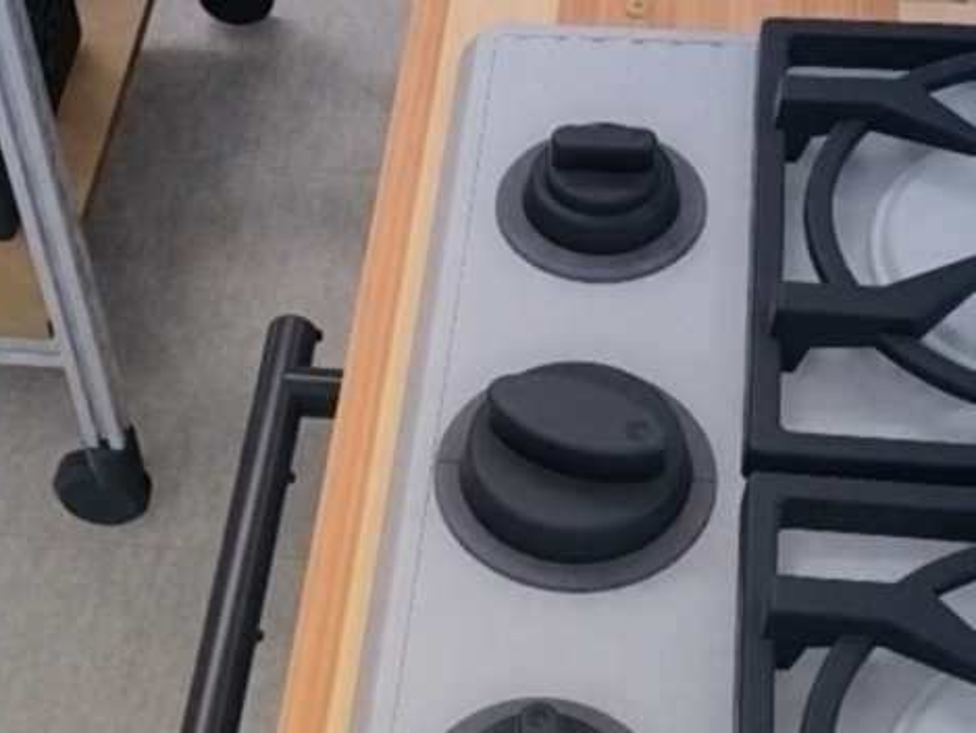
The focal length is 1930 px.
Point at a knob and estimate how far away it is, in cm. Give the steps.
Pixel: (587, 200)
Edge pixels: (522, 189), (679, 189)
Apparent size = 679 − 522 = 157 px
Actual size ≈ 3.6 cm
Depth = focal length × actual size ÷ apparent size = 1930 × 3.6 ÷ 157 = 44.3 cm
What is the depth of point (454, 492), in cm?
40.1
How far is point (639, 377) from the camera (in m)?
0.415
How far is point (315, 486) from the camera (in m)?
1.088
